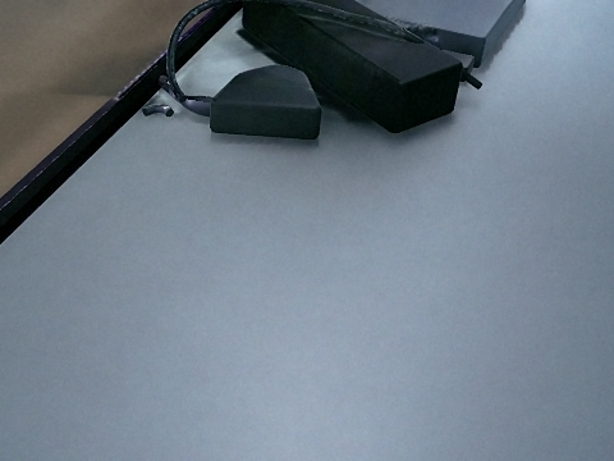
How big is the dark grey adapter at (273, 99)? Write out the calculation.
Physical size ~ 7.6 cm
Endpoints: (213, 96), (319, 103)
Size in the image = sqrt((319 - 213)**2 + (103 - 96)**2) = 106 px
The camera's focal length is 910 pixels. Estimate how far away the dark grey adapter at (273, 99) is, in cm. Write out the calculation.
Depth = focal length * physical size / size in the image = 910 * 7.6 / 106 = 65.2 cm
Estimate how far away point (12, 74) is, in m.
0.693
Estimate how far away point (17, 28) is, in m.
0.748
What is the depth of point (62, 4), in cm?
78.5
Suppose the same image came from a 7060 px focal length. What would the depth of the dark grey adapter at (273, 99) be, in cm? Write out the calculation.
Depth = focal length * physical size / size in the image = 7060 * 7.6 / 106 = 506.2 cm
